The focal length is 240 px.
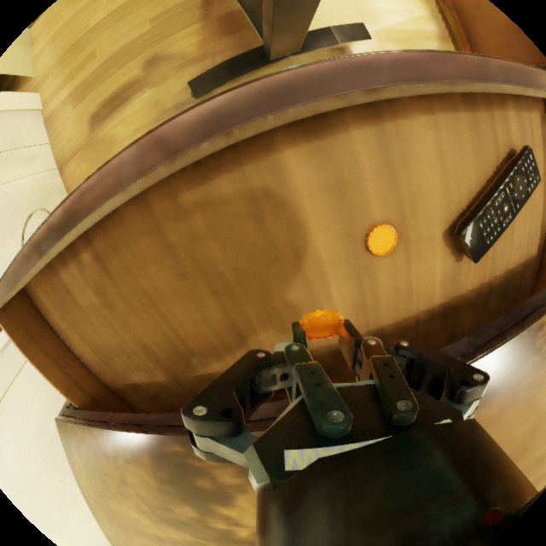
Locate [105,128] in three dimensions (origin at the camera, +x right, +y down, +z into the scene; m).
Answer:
(-0.696, -0.600, 0.694)

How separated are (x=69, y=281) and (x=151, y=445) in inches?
9.22

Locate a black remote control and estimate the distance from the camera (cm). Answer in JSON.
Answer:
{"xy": [491, 216], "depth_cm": 17.6}

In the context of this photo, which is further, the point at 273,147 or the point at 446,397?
the point at 273,147

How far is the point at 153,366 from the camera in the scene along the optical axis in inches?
12.54

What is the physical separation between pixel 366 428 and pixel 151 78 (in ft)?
3.559

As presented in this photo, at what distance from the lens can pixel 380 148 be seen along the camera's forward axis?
0.582ft

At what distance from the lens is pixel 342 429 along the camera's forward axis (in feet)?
0.199

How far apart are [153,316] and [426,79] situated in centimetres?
33.8

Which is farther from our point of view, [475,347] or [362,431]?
[475,347]

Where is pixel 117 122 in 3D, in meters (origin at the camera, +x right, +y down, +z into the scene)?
(-0.630, -0.609, 0.690)

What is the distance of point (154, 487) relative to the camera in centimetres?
18.1

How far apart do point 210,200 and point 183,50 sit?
885mm

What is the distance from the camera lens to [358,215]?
0.209 metres

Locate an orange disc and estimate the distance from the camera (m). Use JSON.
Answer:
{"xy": [319, 326], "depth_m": 0.162}

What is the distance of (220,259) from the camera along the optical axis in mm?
231

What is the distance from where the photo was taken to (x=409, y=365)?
118mm

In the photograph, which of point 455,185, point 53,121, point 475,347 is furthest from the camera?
point 53,121

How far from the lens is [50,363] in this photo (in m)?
0.262
